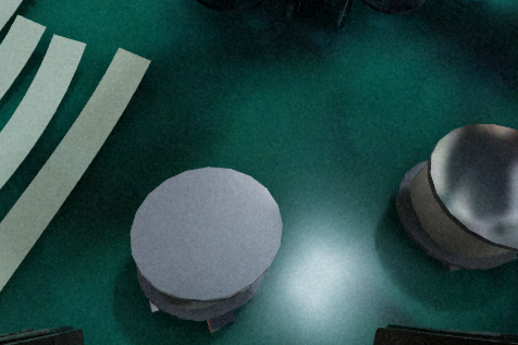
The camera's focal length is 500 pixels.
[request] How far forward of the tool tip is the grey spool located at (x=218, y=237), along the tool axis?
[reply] Looks like 1.2 in.
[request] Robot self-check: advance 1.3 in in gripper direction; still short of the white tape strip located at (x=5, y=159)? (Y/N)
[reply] Y
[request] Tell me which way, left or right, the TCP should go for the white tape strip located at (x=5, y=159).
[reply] Left, as far as I can tell.
